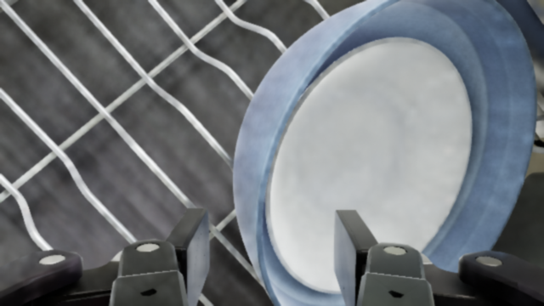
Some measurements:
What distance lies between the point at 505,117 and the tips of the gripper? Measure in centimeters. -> 16.5
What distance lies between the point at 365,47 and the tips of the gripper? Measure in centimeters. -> 9.8
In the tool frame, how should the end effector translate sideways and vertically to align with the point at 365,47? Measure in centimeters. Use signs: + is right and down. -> (4.1, -6.5)
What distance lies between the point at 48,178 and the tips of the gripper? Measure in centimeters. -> 17.2
